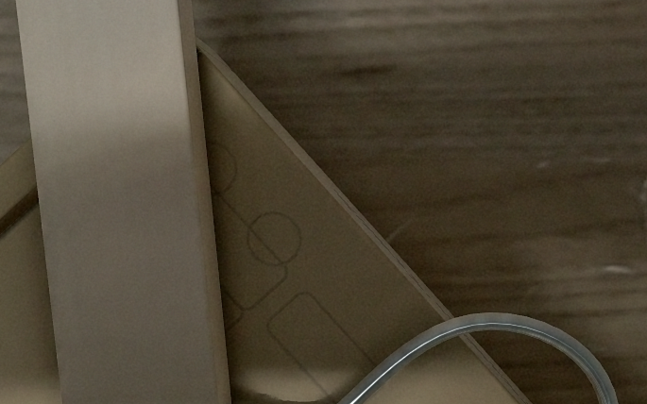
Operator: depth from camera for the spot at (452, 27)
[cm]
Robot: approximately 20.3cm
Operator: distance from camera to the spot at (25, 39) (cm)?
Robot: approximately 12.8cm
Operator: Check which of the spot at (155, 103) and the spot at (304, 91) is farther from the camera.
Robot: the spot at (304, 91)
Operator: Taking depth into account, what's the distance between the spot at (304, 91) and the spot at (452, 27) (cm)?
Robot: approximately 4.4cm
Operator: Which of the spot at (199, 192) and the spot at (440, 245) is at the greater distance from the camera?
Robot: the spot at (440, 245)
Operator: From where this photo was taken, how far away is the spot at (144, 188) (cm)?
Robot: approximately 12.9cm
